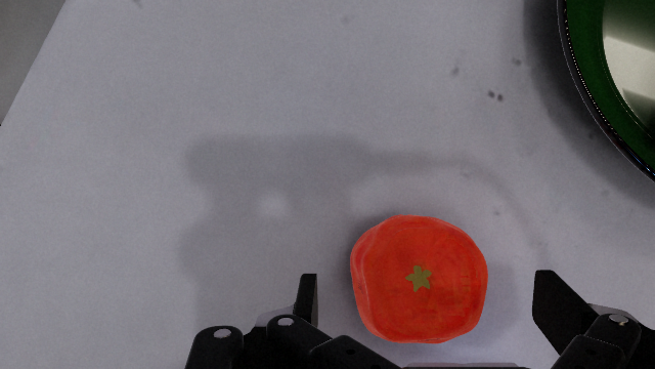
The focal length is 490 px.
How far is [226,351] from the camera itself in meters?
0.134

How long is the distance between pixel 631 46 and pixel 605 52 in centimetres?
1.5

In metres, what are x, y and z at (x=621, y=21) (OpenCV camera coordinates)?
(0.162, -0.090, 0.268)

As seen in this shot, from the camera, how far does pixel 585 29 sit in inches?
10.23

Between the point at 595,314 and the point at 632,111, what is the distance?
0.154 m

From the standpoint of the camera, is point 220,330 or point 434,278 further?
point 434,278

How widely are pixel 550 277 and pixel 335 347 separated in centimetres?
9.7

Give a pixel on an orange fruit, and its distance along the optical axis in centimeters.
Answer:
[406, 299], 20.1 centimeters

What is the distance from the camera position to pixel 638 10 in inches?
10.56

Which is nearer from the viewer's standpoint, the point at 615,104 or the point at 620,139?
the point at 620,139

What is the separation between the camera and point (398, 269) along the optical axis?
0.672 ft

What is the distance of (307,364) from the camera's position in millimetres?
131

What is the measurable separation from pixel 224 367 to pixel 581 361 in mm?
90

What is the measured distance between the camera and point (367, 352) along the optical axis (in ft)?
0.409

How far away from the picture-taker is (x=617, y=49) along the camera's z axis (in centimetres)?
26.5

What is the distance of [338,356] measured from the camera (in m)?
0.123

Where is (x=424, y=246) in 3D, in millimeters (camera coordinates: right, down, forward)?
(41, 26, 204)

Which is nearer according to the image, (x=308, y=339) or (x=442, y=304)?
(x=308, y=339)
